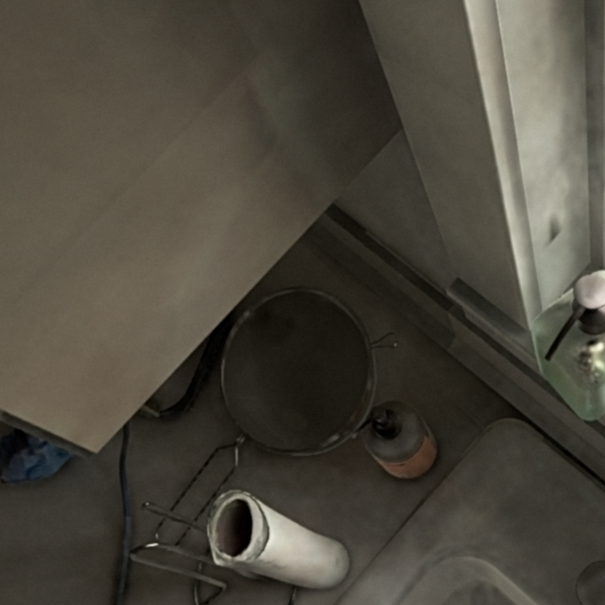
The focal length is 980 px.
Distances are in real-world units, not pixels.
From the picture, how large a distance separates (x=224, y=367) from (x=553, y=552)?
1.434 ft

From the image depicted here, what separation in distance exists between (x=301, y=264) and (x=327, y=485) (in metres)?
0.286

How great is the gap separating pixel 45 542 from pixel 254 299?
1.272ft

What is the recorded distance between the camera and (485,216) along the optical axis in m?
0.685

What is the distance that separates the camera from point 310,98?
63.0 cm

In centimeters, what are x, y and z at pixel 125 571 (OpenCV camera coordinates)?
(-20.5, 31.5, 114.7)

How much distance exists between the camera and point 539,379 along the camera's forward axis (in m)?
1.014

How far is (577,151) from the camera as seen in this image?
67.6cm

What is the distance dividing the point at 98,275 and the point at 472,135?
0.234 metres

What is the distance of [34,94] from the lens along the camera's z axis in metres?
0.477

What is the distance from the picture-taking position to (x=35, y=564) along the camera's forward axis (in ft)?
3.920

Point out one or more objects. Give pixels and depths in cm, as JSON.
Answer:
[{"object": "white paper towel roll", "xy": [250, 522], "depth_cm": 91.3}, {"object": "metal paper towel holder", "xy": [215, 594], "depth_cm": 111.2}, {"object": "sieve", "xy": [297, 398], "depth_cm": 117.6}]

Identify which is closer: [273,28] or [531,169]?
[273,28]

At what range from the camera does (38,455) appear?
117.9 cm

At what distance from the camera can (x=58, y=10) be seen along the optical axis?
1.504ft

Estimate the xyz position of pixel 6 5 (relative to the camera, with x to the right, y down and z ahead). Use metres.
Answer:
(-0.123, -0.124, 0.438)
